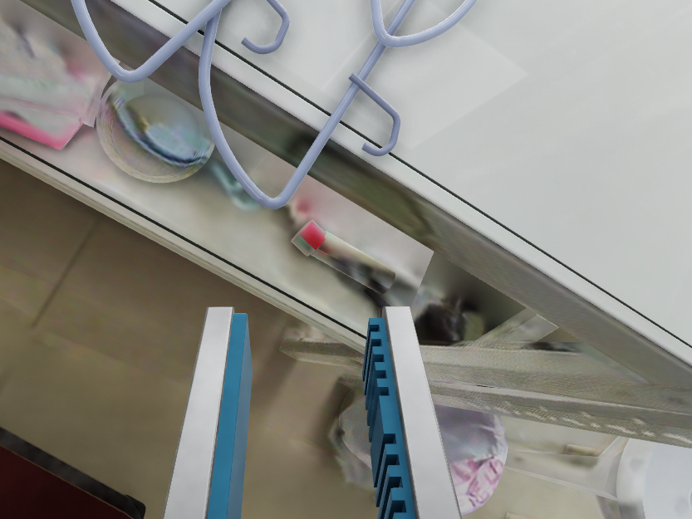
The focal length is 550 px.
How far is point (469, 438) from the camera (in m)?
1.065
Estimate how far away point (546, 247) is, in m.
0.283
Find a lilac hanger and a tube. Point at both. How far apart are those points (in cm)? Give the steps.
Lilac hanger: at (313, 151), depth ≈ 24.2 cm
Tube: at (370, 273), depth ≈ 67.8 cm
Difference in the image plane ≈ 10.6 cm
Depth difference = 67.8 − 24.2 = 43.6 cm
Total distance = √(difference in the image plane² + depth difference²) = √(10.6² + 43.6²) = 44.9 cm
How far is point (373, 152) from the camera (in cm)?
25.3
